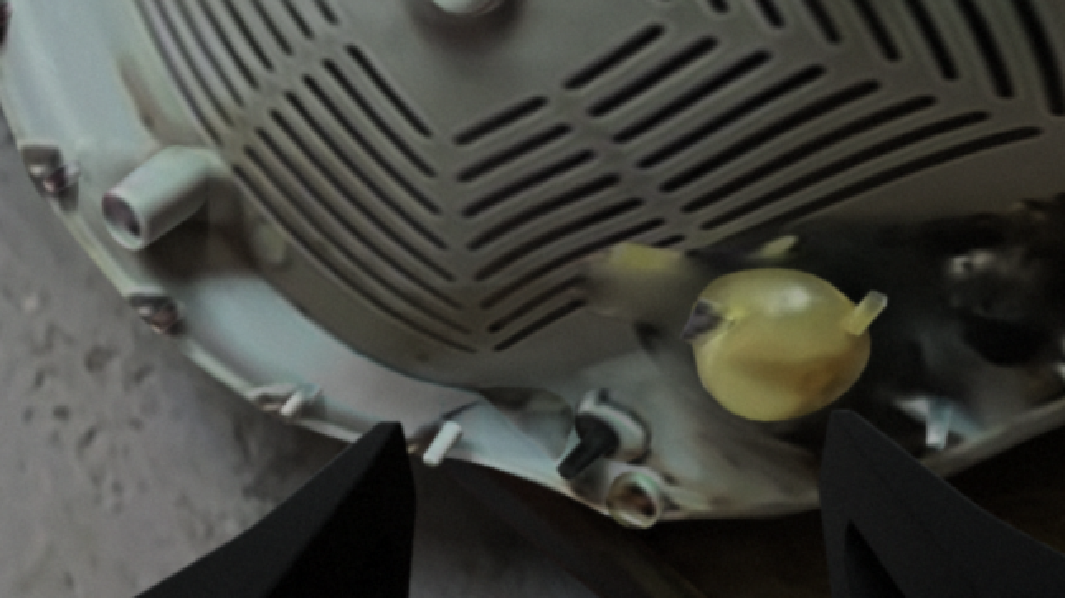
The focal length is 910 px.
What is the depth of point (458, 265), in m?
0.204
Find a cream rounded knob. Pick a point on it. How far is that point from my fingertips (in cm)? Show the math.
Where the fingertips would meet: at (616, 454), depth ≈ 11.5 cm
Cream rounded knob: at (783, 347), depth ≈ 18.6 cm
Ahead = object depth - fingertip depth = 18.6 - 11.5 = 7.1 cm
Right of the fingertips ≈ 3.6 cm
Down from the fingertips ≈ -0.6 cm
Straight-line distance = √(ahead² + right² + down²) = √(7.1² + 3.6² + (-0.6)²) = 8.0 cm
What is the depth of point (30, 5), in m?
0.192
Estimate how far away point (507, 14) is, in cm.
15.4
